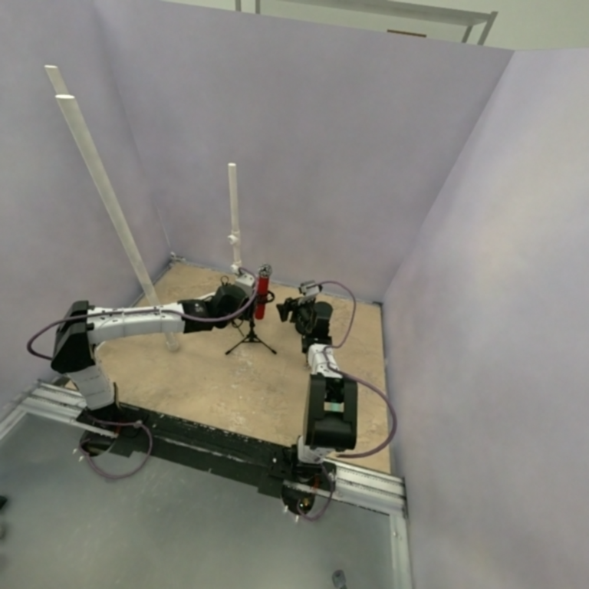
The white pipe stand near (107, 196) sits 0.504 metres from the camera.
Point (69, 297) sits 0.832 metres from the camera.
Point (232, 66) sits 0.728 metres from the camera.
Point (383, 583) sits 0.576 metres from the camera.
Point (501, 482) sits 0.420 metres from the camera.
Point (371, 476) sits 0.730 metres from the camera.
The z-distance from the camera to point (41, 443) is 0.693 metres.
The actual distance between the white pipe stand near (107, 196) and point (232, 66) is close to 0.572 metres.
